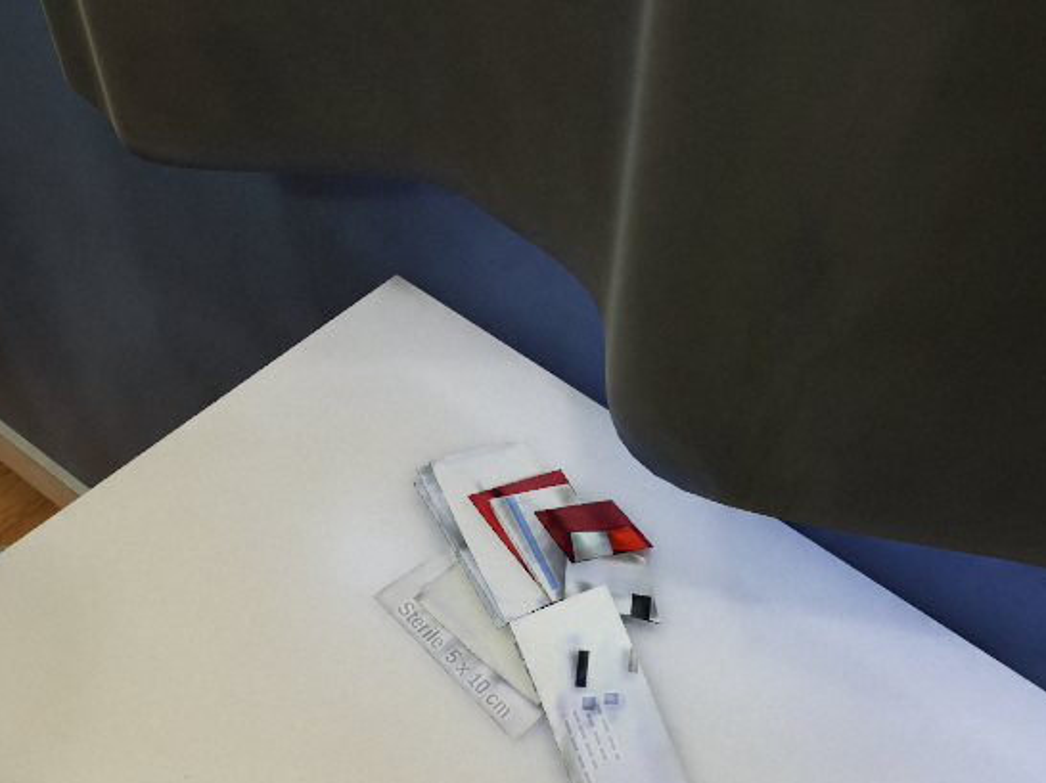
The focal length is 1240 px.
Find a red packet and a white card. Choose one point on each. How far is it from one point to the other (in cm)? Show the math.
Red packet: pixel (613, 527), depth ≈ 65.2 cm
White card: pixel (585, 575), depth ≈ 62.7 cm
Offset across the image ≈ 2.9 cm
Depth offset = 65.2 − 62.7 = 2.5 cm
Straight-line distance = √(offset across the image² + depth offset²) = √(2.9² + 2.5²) = 3.8 cm
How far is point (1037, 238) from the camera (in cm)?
38.2
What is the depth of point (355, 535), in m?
0.644
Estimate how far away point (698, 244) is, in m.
0.420
